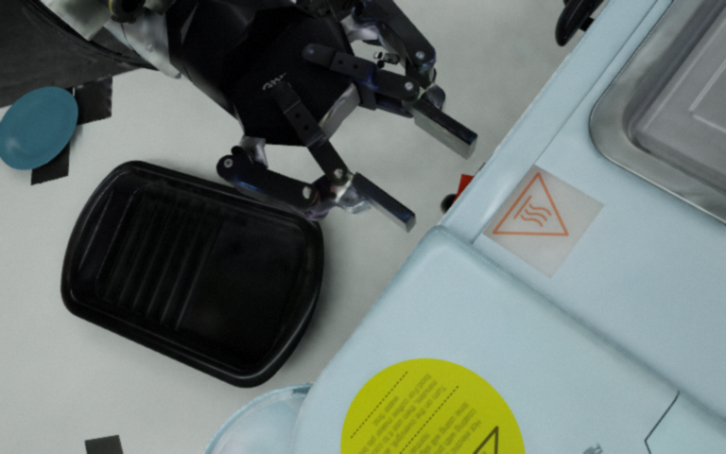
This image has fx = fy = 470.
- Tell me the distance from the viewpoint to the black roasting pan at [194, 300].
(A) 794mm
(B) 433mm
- B
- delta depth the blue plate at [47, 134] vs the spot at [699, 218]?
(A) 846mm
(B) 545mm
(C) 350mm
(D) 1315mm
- C
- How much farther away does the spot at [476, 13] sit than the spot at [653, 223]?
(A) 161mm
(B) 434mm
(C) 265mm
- C
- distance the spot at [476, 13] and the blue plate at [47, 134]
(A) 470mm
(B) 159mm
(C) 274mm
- A
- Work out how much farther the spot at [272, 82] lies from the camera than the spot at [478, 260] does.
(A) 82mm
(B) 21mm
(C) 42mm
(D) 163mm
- A
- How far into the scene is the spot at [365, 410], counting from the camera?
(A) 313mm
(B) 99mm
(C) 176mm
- C
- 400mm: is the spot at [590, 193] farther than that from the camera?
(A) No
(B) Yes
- A
